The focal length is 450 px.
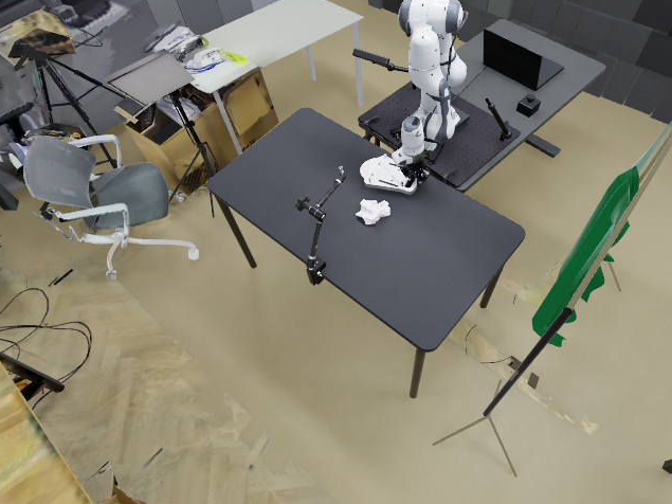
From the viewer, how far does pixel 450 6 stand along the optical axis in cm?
148.4

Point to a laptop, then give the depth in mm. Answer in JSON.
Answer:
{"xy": [495, 57], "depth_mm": 2333}

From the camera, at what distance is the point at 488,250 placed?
1808 mm

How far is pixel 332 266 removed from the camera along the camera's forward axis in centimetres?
184.0

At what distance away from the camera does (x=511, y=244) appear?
1813 mm

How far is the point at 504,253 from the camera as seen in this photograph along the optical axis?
1793 millimetres

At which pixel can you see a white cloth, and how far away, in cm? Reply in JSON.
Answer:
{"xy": [379, 211], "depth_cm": 190.9}

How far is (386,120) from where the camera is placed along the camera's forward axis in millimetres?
2263

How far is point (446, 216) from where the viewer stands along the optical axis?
6.294 feet

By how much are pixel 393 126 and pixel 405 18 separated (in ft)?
2.36

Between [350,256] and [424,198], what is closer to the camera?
[350,256]

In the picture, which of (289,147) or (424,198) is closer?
(424,198)

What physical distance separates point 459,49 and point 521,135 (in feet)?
2.39

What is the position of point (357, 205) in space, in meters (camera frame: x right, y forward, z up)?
(0.093, 1.996, 0.203)

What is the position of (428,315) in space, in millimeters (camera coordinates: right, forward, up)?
(344, 1684, -235)

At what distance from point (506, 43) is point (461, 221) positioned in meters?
0.99

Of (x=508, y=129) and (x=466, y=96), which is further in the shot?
(x=466, y=96)

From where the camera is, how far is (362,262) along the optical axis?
183.7cm

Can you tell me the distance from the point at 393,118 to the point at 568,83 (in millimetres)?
944

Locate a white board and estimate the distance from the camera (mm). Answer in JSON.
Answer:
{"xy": [389, 178], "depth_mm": 2024}
